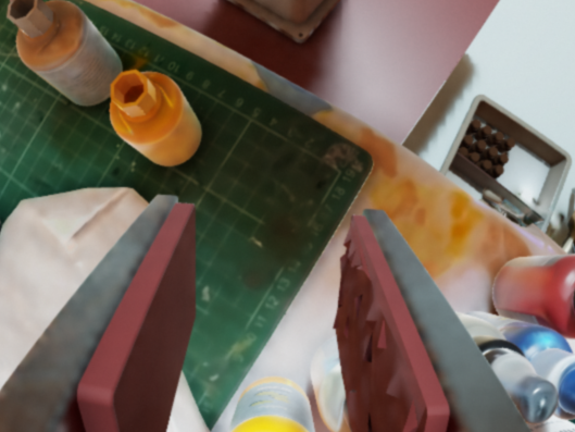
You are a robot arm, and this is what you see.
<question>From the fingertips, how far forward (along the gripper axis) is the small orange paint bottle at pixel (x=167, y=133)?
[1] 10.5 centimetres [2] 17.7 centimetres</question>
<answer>[1]</answer>
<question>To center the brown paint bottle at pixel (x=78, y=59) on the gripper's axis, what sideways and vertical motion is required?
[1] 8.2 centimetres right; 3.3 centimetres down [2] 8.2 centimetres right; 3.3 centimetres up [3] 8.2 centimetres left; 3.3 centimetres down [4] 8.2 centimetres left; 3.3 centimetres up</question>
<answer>[4]</answer>
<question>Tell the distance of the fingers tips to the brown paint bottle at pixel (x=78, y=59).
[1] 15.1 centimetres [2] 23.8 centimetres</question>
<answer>[1]</answer>
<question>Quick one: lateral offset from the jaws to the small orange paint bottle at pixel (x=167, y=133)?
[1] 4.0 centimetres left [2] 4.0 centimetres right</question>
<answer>[1]</answer>
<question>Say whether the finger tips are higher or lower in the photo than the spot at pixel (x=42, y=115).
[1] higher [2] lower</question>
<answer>[2]</answer>
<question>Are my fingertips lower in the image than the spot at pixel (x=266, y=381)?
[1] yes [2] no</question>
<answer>[2]</answer>
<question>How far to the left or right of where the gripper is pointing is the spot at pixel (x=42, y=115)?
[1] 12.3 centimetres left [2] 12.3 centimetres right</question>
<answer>[1]</answer>
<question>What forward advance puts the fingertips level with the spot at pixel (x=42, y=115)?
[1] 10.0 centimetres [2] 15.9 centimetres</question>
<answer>[2]</answer>
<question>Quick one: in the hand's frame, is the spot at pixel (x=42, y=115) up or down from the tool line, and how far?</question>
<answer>0.4 centimetres up</answer>
